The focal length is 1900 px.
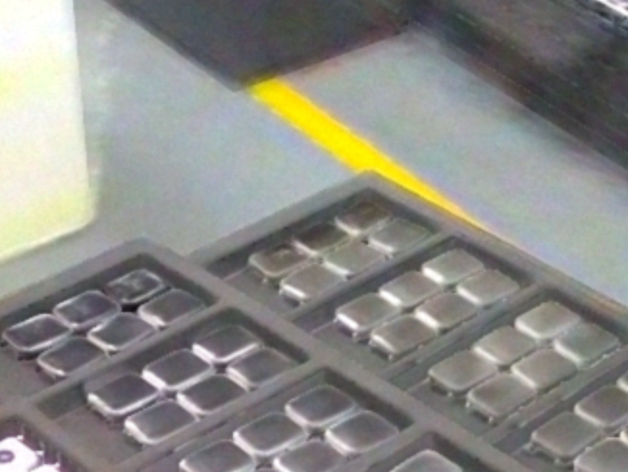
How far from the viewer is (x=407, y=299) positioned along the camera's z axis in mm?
1478

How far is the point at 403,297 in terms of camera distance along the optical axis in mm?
1480

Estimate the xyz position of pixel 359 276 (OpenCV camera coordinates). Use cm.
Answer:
(3.5, 3.2, 149.1)

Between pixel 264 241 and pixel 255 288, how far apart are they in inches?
1.82

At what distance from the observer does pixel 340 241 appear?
1.546 metres

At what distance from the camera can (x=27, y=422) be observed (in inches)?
50.78

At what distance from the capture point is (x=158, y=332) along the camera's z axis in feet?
4.618

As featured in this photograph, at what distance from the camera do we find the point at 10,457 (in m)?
1.270

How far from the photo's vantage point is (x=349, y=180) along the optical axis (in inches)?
63.51

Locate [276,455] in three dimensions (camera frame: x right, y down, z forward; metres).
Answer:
(-0.025, 0.148, 1.284)

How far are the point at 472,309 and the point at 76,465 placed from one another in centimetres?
36.5

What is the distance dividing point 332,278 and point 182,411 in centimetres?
23.1

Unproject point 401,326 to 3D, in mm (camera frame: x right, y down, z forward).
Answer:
(67, 69, 1448)

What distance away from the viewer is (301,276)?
4.932 ft

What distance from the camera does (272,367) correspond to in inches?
53.66
